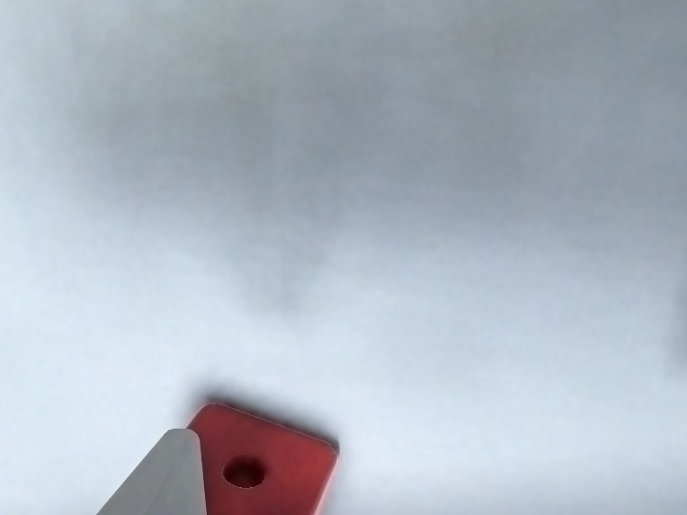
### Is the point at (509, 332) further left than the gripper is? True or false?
False

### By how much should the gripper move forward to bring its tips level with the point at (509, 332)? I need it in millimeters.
Approx. 38 mm

